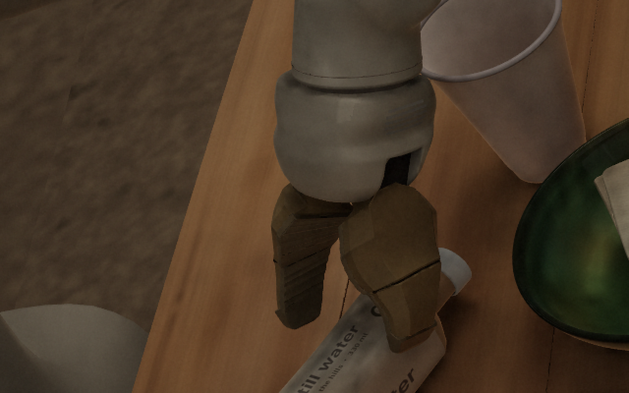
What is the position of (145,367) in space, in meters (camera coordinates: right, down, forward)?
(-0.114, 0.116, 1.649)

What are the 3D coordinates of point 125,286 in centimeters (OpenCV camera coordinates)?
(-19.4, 9.2, 250.5)

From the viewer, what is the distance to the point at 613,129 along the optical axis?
5.023ft

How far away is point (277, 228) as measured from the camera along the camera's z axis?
1494mm

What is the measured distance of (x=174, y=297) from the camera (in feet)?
5.552

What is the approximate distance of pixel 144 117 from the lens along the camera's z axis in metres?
2.716

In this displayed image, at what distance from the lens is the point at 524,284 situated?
57.54 inches

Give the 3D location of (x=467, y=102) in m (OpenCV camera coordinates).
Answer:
(0.097, -0.060, 1.555)

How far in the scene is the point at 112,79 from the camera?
9.194ft

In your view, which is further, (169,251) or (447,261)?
(169,251)

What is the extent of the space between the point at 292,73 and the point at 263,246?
0.267 meters

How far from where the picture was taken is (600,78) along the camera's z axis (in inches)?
65.68

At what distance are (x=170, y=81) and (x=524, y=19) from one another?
1.184 meters

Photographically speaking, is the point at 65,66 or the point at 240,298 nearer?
the point at 240,298

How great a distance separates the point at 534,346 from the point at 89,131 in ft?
4.296

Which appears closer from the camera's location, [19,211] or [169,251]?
[169,251]

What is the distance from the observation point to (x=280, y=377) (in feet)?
5.193

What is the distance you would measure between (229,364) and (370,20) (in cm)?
31.8

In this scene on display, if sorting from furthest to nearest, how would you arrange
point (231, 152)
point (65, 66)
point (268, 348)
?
point (65, 66) → point (231, 152) → point (268, 348)

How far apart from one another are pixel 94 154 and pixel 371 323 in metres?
1.241

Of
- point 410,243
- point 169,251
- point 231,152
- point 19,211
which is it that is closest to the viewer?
point 410,243

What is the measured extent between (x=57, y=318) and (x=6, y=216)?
66.9 centimetres

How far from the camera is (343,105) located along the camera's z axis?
141.7cm
